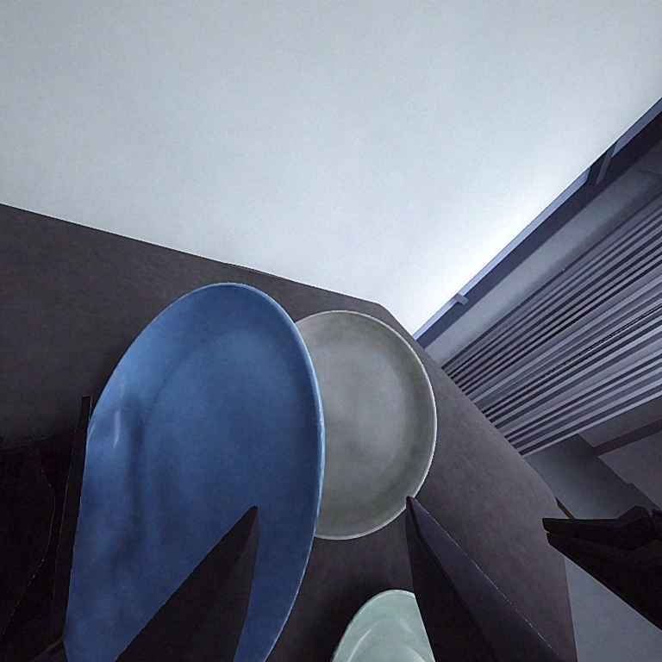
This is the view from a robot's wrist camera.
Operator: So how far away from us is the surface at x=28, y=597 in this picture?
Robot: approximately 12.0 cm
Operator: ok so the surface at x=2, y=227 and the surface at x=146, y=466, which one is further away from the camera in this shot
Robot: the surface at x=2, y=227
Operator: what depth is the surface at x=336, y=367 at
Robot: approximately 24.5 cm
Operator: Estimate how far the surface at x=389, y=579 lies from the surface at x=568, y=37 in the physical scene.
Robot: approximately 108.1 cm
Operator: How far is the surface at x=389, y=579 from me, looking through this camera?
Robot: approximately 23.1 cm
Operator: Distance from camera to the surface at x=133, y=612: does it exceed 4.9 cm?
Robot: yep
Operator: From the surface at x=28, y=597, how far is the surface at x=2, y=227?
Robot: approximately 37.6 cm
